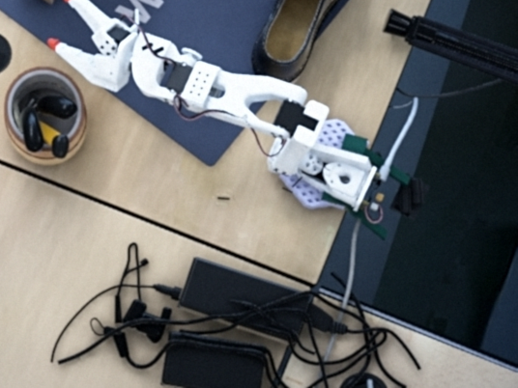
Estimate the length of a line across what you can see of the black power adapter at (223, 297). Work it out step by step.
True size ≈ 5.7 cm
Edges: (218, 314), (233, 268)
Size in the image = √((233 − 218)² + (314 − 268)²) = 48 px
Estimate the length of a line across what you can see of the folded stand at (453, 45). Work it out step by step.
True size ≈ 3.9 cm
Edges: (448, 59), (459, 30)
Size in the image = √((459 − 448)² + (59 − 30)²) = 31 px
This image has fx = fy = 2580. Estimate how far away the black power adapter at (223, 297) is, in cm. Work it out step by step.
Distance = focal length × true size / size in the image = 2580 × 5.7 / 48 = 306.4 cm
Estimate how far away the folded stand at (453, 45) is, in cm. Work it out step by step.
Distance = focal length × true size / size in the image = 2580 × 3.9 / 31 = 324.6 cm
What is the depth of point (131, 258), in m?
3.069
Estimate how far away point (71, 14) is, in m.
3.128
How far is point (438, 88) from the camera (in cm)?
387.5
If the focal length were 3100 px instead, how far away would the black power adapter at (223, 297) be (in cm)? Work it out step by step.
Distance = focal length × true size / size in the image = 3100 × 5.7 / 48 = 368.1 cm
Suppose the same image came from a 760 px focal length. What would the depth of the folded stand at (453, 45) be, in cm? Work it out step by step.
Distance = focal length × true size / size in the image = 760 × 3.9 / 31 = 95.6 cm
